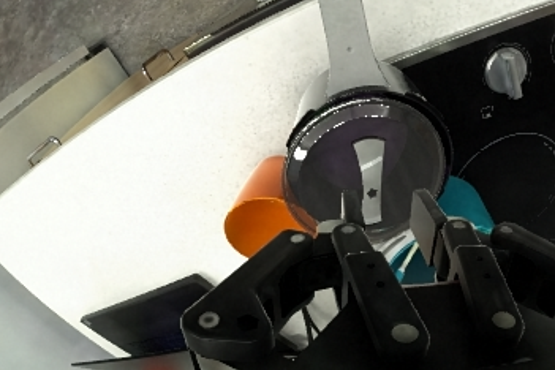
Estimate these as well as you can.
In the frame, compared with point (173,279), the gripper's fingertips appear higher.
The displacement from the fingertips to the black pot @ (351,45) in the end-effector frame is 0.5 inches left, 3.0 inches up and 1.9 inches forward.
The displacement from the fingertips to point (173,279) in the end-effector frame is 9.1 inches left, 8.8 inches down and 8.6 inches forward.
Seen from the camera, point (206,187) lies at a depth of 14.1 inches.
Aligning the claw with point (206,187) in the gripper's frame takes 5.8 inches left and 2.4 inches down.
